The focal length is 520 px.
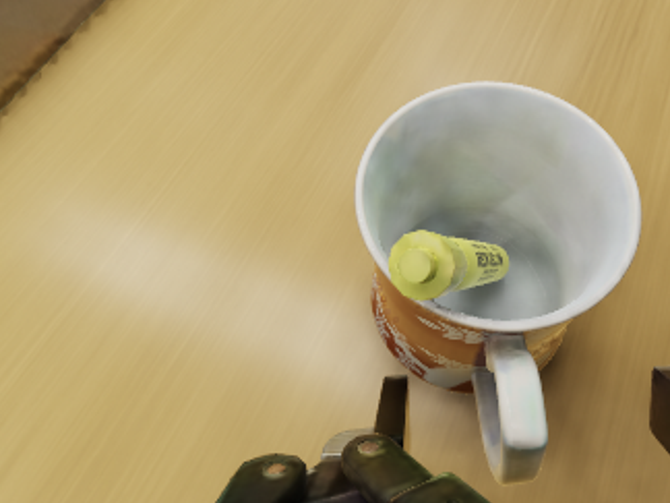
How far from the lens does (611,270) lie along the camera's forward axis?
144 mm

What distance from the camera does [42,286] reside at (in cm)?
27.1

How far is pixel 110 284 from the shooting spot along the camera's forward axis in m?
0.267

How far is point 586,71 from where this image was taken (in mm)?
291

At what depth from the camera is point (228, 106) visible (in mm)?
309

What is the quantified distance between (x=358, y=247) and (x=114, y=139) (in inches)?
5.81

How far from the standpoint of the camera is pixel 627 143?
265mm

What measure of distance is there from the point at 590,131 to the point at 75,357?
0.233 m

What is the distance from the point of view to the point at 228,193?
28.2 centimetres

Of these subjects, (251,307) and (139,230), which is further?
(139,230)

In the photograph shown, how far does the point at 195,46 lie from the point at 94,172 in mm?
98

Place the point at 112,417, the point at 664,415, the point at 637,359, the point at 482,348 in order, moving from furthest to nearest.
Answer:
the point at 112,417, the point at 637,359, the point at 482,348, the point at 664,415

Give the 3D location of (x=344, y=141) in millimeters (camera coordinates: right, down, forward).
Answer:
(7, -60, 288)

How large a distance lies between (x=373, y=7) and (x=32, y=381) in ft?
0.898

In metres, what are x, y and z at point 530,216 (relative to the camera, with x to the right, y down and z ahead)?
(0.090, -0.016, 0.224)

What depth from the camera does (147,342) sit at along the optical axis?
0.251 meters

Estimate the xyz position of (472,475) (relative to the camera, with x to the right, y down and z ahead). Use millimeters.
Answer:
(57, 91, 205)

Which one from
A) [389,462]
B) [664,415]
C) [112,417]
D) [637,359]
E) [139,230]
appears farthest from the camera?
[139,230]

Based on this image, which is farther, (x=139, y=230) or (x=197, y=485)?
(x=139, y=230)

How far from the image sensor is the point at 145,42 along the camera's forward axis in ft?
1.110

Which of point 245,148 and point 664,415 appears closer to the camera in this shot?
point 664,415

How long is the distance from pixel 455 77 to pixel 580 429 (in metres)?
0.206

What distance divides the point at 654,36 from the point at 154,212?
0.316 m
